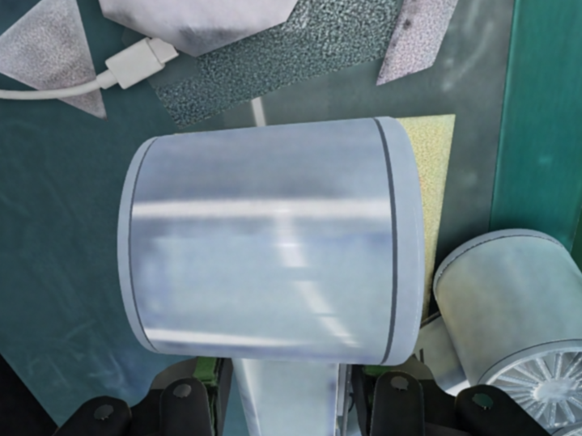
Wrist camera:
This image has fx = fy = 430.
Give me the range from the camera to the small speckled triangle located at (58, 47). Use a full sentence.
Answer:
The camera is separated from the small speckled triangle located at (58, 47) by 145 mm.
Kindly provide the distance between the dark speckled scrap located at (206, 89) and the white cable plug located at (123, 72). Use a full sentence.
Answer:
A straight line from the dark speckled scrap located at (206, 89) to the white cable plug located at (123, 72) would be 28 mm long.
I need the actual distance from the white charging cable located at (93, 87) to the long flat strip located at (414, 54), not the on-screen one. Use a full sentence.
Answer:
The straight-line distance between the white charging cable located at (93, 87) and the long flat strip located at (414, 54) is 113 mm.
Which is further into the scene, the white cable plug located at (123, 72) or the spot at pixel (215, 365)? Use a full sentence.
Answer:
Of the white cable plug located at (123, 72) and the spot at pixel (215, 365), the one with the larger depth is the white cable plug located at (123, 72).
How far does the spot at pixel (412, 277) lie from the point of view of this shot? Use a full sentence.
Answer:
The camera is separated from the spot at pixel (412, 277) by 78 mm.
Estimate the distance between the camera and the dark speckled scrap located at (206, 89). Use a full sentence.
Answer:
The photo places the dark speckled scrap located at (206, 89) at a depth of 154 mm.
